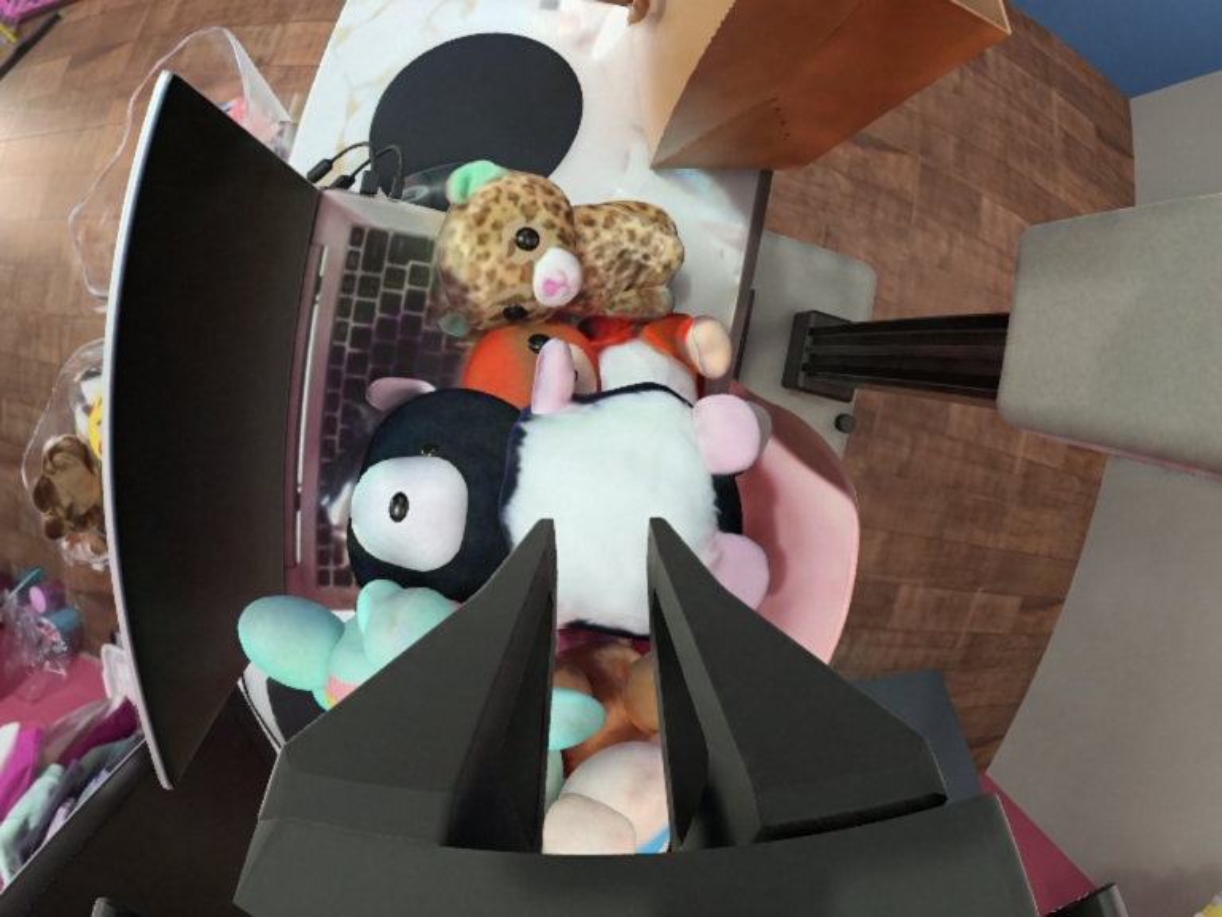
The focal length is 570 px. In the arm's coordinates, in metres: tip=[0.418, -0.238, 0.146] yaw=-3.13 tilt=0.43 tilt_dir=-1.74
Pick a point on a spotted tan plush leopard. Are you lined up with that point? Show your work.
Spotted tan plush leopard: at (527, 241)
Going straight down, the gripper lands at: (572, 429)
Gap right in the picture ≈ -0.025 m
Gap up in the picture ≈ 0.114 m
Picture right, in the arm's axes = (cos(yaw), sin(yaw)) = (cos(-3.13), sin(-3.13)) = (-1.000, -0.012)
Picture up, in the arm's axes = (-sin(yaw), cos(yaw)) = (0.012, -1.000)
Move = gap right × picture right + gap up × picture up = -0.025 × (-1.000, -0.012) + 0.114 × (0.012, -1.000) = (0.026, -0.114) m
Target = tip + move = (0.418, -0.238) + (0.026, -0.114) = (0.444, -0.352) m
Distance to move = √(0.026² + (-0.114)²) = 0.117 m
Lined up (within 0.02 m)? 0.117 ≥ 0.02, so no
